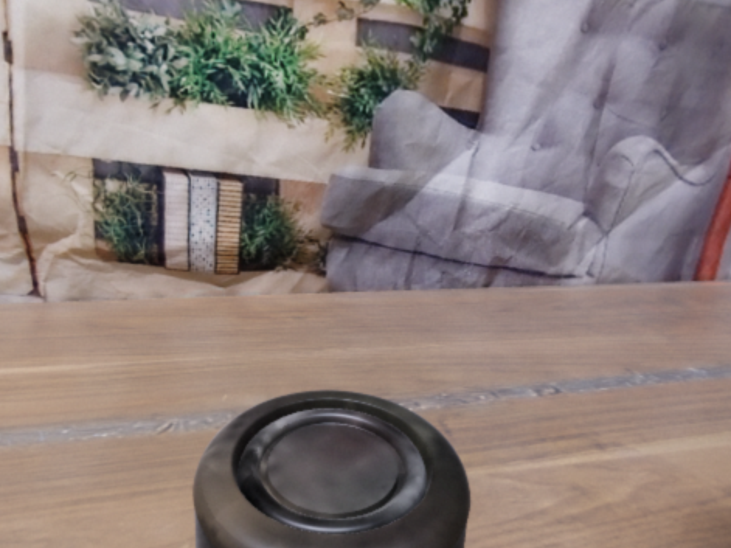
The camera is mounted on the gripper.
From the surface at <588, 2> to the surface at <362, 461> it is 67 centimetres.
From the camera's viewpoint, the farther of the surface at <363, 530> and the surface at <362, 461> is the surface at <362, 461>.
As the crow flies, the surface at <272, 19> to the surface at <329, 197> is 21 centimetres.
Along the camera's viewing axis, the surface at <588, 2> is 57 centimetres out.
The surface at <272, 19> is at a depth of 47 centimetres.
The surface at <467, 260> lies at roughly 63 centimetres from the camera.
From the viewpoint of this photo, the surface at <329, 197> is 53 centimetres away.
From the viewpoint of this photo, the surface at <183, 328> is 45 centimetres away.
